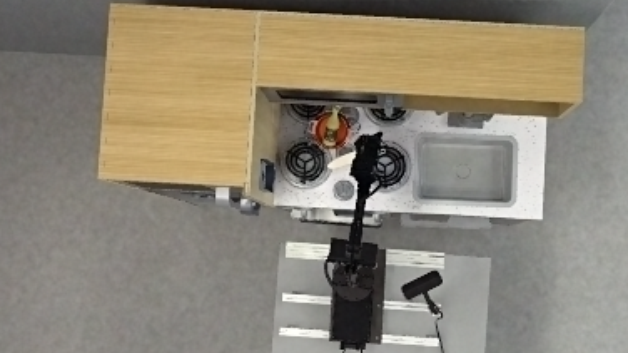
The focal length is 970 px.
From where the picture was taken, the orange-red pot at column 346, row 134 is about 8.1 feet away.
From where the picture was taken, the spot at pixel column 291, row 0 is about 7.5 feet away.
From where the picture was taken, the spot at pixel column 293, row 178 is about 8.2 feet away.
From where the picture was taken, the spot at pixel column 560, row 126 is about 10.0 feet away.
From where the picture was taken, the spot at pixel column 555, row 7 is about 7.2 feet away.
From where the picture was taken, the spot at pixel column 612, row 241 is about 9.9 feet away.
